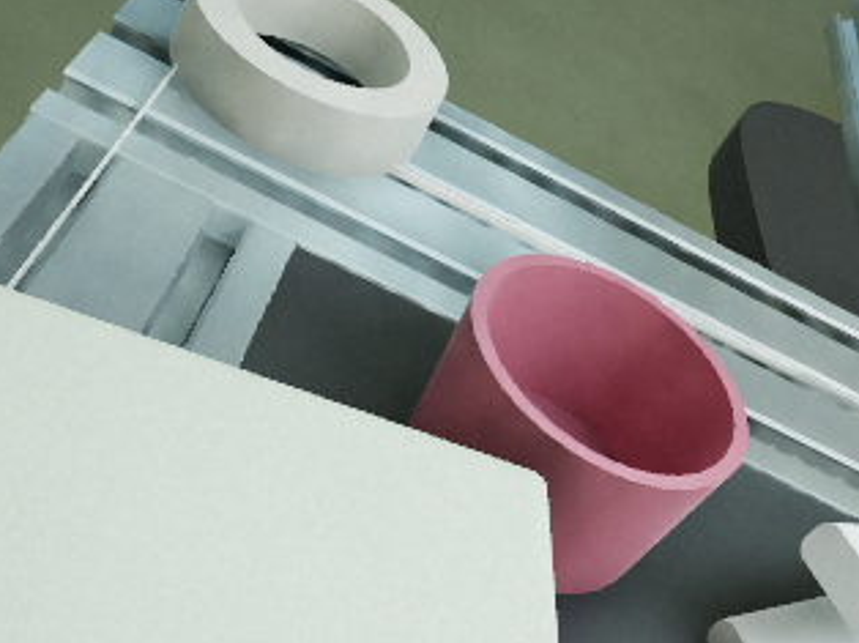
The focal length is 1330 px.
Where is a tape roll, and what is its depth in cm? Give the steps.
Position in the image: (313, 116)
Endpoints: (183, 2), (429, 125)
Apparent size = sqrt((429 - 183)^2 + (125 - 2)^2) = 275 px
Physical size ≈ 6.2 cm
Depth = focal length * physical size / apparent size = 1330 * 6.2 / 275 = 30.0 cm
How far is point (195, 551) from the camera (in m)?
0.168
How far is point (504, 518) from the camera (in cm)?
20.0
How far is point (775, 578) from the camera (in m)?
0.281
